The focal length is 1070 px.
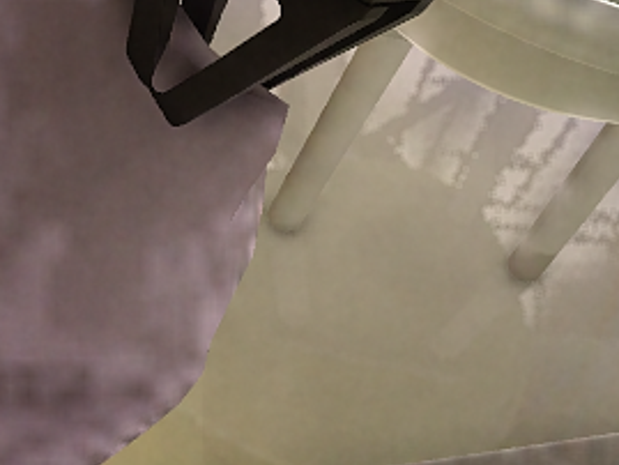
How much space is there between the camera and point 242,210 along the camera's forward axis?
0.974 feet

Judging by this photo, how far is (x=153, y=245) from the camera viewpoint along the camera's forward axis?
0.939 ft

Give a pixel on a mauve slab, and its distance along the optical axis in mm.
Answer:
(56, 277), 288 mm

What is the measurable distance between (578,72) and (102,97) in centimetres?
27.2

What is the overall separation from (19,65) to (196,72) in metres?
0.05

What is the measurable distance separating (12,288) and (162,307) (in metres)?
0.04

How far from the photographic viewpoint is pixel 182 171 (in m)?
0.29

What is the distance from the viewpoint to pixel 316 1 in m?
0.25

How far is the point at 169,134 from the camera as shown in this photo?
11.25 inches

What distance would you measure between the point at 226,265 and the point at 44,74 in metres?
0.07

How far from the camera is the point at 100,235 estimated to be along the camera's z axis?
0.29 m

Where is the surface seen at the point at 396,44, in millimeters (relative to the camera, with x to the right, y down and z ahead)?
(54, -118, 681)

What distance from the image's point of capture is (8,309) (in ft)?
0.95

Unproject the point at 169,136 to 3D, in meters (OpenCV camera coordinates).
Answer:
(-0.038, -0.026, 0.286)

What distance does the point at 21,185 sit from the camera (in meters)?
0.29
